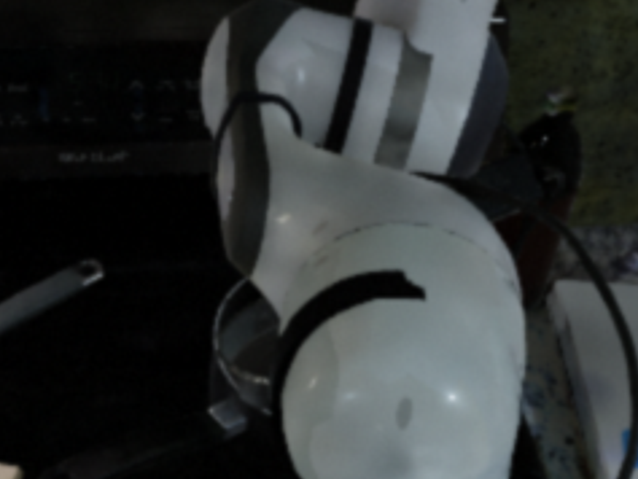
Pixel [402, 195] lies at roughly 63 centimeters from the camera.
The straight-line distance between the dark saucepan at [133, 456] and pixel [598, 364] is 48 centimeters.
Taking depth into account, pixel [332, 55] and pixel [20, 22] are 42 centimeters apart.
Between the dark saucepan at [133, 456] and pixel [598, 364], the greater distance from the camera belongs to pixel [598, 364].
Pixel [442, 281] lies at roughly 57 centimeters from the camera.
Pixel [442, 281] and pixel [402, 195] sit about 7 centimeters from each other.
